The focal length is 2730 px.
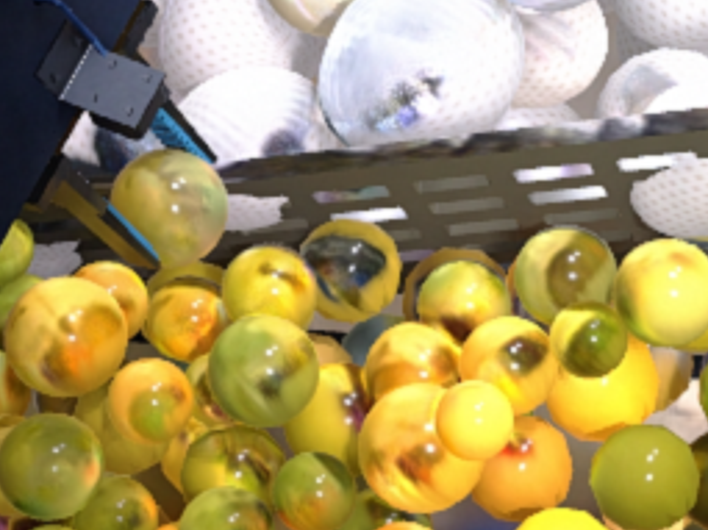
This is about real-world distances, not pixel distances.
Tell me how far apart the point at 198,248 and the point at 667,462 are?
0.808 feet

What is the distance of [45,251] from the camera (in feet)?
4.698

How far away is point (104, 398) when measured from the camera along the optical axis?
1.367m

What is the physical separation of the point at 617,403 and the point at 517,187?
0.386 feet

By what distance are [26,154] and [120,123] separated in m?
0.039

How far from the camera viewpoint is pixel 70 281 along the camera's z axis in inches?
53.09

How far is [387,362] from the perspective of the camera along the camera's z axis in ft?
4.323

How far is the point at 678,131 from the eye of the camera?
127.4 centimetres

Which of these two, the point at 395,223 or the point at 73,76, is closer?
the point at 73,76

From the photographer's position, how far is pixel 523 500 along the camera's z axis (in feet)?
4.284

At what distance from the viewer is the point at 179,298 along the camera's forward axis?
1.376 meters

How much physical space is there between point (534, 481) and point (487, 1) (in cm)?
23.3

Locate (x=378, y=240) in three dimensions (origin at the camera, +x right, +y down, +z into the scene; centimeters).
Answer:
(1.3, -1.3, 137.0)

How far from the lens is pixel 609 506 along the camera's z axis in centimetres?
126.9

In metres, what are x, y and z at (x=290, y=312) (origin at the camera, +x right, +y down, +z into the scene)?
(-0.031, 0.023, 1.343)
